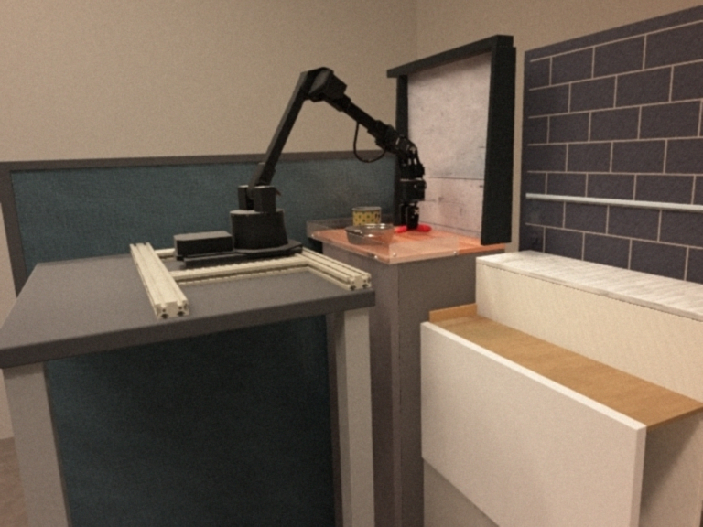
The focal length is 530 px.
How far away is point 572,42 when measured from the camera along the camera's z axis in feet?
3.142

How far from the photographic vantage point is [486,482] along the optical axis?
89.1 centimetres

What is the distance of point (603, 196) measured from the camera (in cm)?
93.6

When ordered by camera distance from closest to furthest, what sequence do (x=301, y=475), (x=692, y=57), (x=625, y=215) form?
(x=692, y=57)
(x=625, y=215)
(x=301, y=475)

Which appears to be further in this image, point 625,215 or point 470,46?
point 470,46

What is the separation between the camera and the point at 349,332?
2.579 ft

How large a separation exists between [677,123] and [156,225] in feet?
3.321

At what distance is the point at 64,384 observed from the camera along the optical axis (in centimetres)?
115.3

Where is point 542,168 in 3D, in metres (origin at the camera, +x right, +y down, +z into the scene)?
(0.380, -0.189, 1.057)

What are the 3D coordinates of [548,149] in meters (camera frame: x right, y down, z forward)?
(0.385, -0.223, 1.037)

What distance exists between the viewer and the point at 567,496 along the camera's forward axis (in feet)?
2.387

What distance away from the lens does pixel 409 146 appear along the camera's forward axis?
1.195 metres

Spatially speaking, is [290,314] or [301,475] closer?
[290,314]

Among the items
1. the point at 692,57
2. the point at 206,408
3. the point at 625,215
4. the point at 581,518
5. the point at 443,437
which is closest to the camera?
the point at 581,518

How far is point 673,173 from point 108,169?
1.056 m

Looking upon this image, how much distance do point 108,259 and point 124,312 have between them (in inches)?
17.79

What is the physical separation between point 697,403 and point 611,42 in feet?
1.927

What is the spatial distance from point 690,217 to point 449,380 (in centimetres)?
46.3

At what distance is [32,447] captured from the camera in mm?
628

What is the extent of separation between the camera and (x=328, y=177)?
1351 mm

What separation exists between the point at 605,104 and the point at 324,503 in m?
1.239

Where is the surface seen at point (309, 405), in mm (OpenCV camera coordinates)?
(-113, 385, 1436)

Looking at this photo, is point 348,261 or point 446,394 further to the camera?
point 348,261
